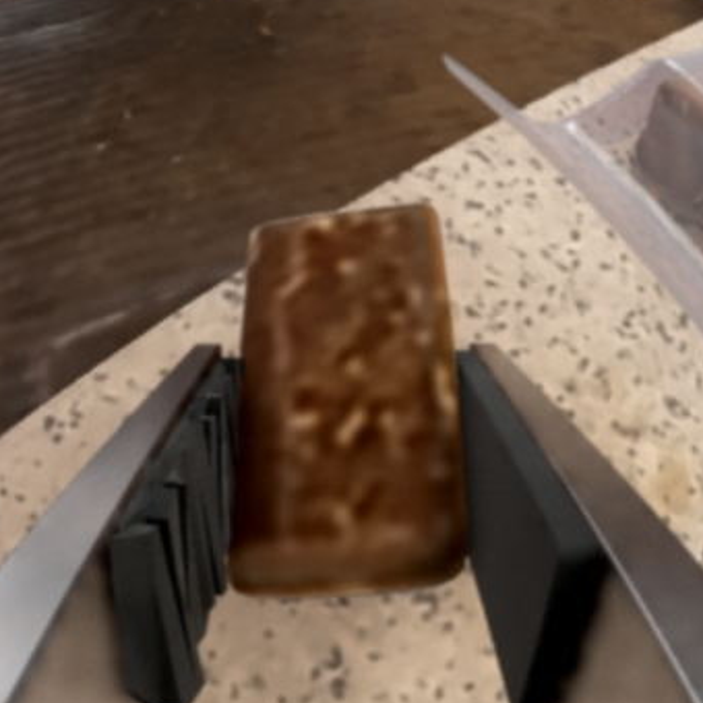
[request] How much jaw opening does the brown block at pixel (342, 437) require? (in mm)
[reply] 28
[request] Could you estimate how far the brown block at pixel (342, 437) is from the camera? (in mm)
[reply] 75
